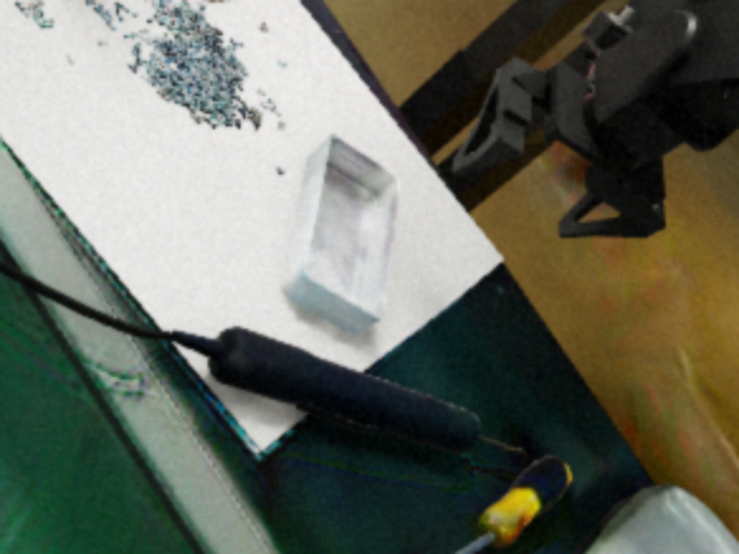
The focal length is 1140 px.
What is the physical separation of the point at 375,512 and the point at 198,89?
316mm

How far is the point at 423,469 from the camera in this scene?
2.448 ft

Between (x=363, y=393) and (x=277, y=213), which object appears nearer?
(x=363, y=393)

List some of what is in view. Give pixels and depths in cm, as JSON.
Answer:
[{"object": "black cord", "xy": [84, 312], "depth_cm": 62.3}, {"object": "black corded electric screwdriver", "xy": [277, 363], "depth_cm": 66.6}, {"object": "white rectangular tray", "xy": [360, 203], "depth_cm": 84.7}]

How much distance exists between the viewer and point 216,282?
716 mm

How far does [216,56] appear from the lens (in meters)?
0.83

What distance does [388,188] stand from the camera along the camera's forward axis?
33.58 inches

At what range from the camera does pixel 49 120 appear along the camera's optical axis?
0.70 m

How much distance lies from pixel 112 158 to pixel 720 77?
1.206ft

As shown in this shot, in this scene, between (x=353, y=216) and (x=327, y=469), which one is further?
(x=353, y=216)

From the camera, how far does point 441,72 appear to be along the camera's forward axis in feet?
4.59

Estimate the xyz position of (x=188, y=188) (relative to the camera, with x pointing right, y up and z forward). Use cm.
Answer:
(-11.5, 5.7, 74.5)

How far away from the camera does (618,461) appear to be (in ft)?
2.92

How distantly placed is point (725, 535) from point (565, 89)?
0.39 m

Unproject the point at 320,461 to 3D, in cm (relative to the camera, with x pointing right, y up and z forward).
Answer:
(-2.9, -11.1, 69.4)

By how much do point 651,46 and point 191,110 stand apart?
0.31 meters

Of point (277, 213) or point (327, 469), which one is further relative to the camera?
point (277, 213)

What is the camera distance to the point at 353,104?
2.998ft
